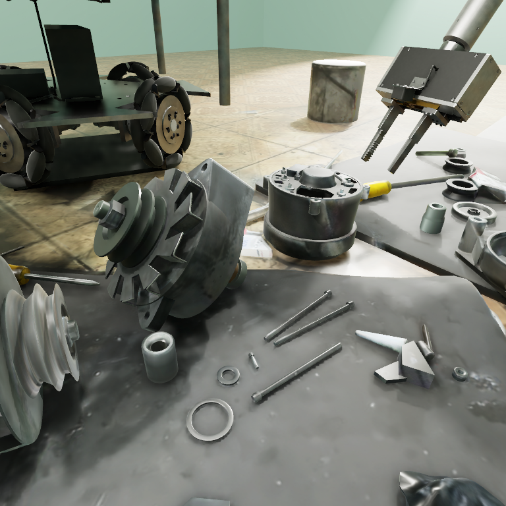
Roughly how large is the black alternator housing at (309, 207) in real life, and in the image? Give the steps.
Actual span ≈ 12.3 cm
Edge pixels: (296, 258), (321, 166)
Span in the image = √((321 - 296)² + (258 - 166)²) = 95 px
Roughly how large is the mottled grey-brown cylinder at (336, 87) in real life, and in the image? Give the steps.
Actual span ≈ 18.7 cm
Edge pixels: (333, 123), (339, 60)
Span in the image = √((339 - 333)² + (123 - 60)²) = 63 px
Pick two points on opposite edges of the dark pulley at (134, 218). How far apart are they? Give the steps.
Actual span ≈ 7.2 cm
Edge pixels: (112, 262), (150, 190)
Span in the image = √((150 - 112)² + (262 - 190)²) = 81 px
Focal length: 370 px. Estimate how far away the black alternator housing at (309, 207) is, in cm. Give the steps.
Depth = focal length · actual span / span in the image = 370 · 12.3 / 95 = 47.9 cm
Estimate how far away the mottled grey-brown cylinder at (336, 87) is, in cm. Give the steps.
Depth = focal length · actual span / span in the image = 370 · 18.7 / 63 = 109.8 cm
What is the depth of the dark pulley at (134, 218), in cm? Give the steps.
Depth = focal length · actual span / span in the image = 370 · 7.2 / 81 = 32.9 cm
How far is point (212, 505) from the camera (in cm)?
23.5
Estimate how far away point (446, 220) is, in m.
0.580
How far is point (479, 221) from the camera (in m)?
0.464
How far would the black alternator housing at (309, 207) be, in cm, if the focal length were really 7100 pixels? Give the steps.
Depth = focal length · actual span / span in the image = 7100 · 12.3 / 95 = 919.3 cm
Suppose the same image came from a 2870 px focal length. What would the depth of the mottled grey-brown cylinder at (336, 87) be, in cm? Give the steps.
Depth = focal length · actual span / span in the image = 2870 · 18.7 / 63 = 851.9 cm
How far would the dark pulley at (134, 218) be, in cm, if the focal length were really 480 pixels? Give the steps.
Depth = focal length · actual span / span in the image = 480 · 7.2 / 81 = 42.7 cm
